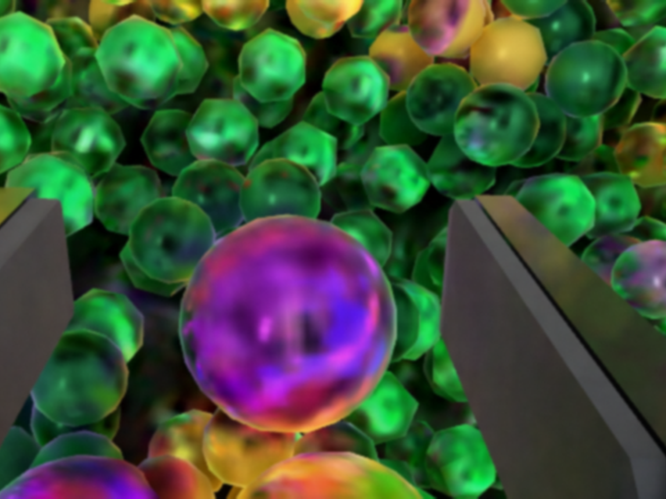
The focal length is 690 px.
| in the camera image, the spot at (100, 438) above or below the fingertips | below |
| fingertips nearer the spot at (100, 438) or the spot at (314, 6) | the spot at (100, 438) |
